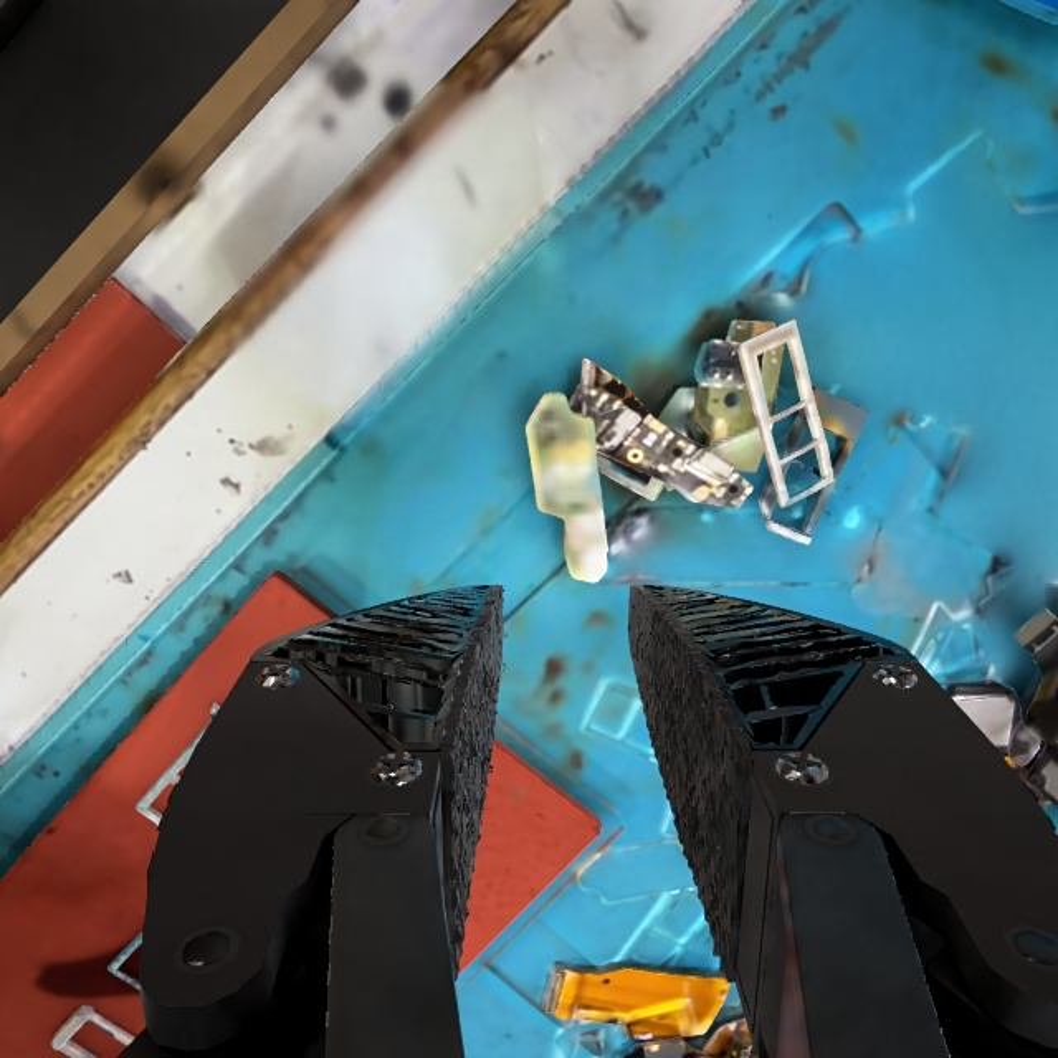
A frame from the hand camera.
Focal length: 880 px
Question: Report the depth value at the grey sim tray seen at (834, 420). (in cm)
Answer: The camera is 19.9 centimetres from the grey sim tray seen at (834, 420).

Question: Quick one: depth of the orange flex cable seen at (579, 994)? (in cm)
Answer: The camera is 23.3 centimetres from the orange flex cable seen at (579, 994).

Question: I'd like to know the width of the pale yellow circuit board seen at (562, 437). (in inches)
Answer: Around 0.6 inches across.

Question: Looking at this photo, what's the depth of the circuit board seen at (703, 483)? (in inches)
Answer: Depth: 7.6 inches.

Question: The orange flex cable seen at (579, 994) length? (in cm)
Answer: I make the orange flex cable seen at (579, 994) about 4.6 centimetres.

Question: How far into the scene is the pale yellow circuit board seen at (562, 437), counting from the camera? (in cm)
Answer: The camera is 19.1 centimetres from the pale yellow circuit board seen at (562, 437).

